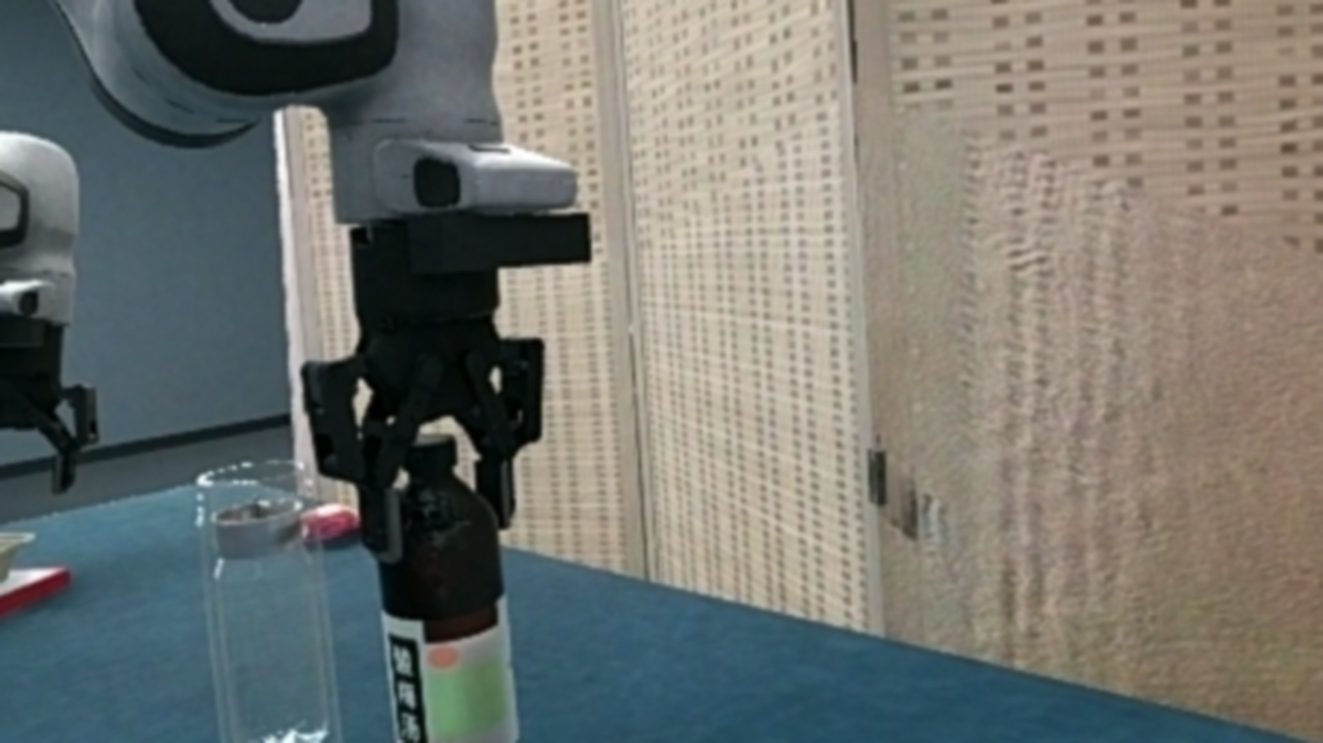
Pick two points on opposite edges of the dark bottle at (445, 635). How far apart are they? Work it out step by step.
Physical size ≈ 6.4 cm
Opposite edges: (385, 641), (509, 629)
Size in pixels = sqrt((509 - 385)^2 + (641 - 629)^2) = 125 px
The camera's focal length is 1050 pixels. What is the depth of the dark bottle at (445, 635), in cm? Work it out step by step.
Distance from the camera = focal length * physical size / size in pixels = 1050 * 6.4 / 125 = 53.8 cm
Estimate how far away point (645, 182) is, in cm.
116.1
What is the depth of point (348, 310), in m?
1.415
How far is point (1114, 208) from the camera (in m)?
0.759
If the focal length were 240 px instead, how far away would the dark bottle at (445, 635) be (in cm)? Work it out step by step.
Distance from the camera = focal length * physical size / size in pixels = 240 * 6.4 / 125 = 12.3 cm
